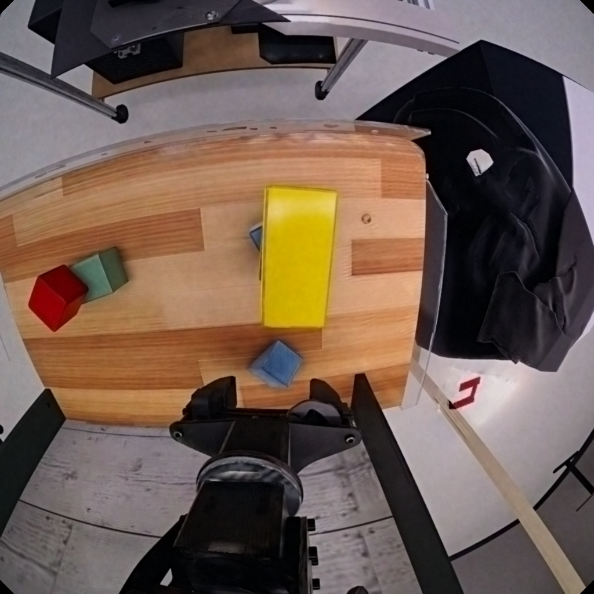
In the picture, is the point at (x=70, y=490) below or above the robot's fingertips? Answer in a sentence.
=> The point at (x=70, y=490) appears below the robot's fingertips in the picture.
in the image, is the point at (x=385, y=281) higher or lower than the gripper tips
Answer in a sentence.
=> The point at (x=385, y=281) is higher in the image.
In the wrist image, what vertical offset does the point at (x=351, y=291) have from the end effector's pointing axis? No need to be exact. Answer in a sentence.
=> I'd say 7 cm up.
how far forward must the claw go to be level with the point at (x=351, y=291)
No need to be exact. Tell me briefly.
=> About 3 cm, forward only.
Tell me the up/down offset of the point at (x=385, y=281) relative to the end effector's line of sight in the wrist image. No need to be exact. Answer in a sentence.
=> Go 8 cm up.
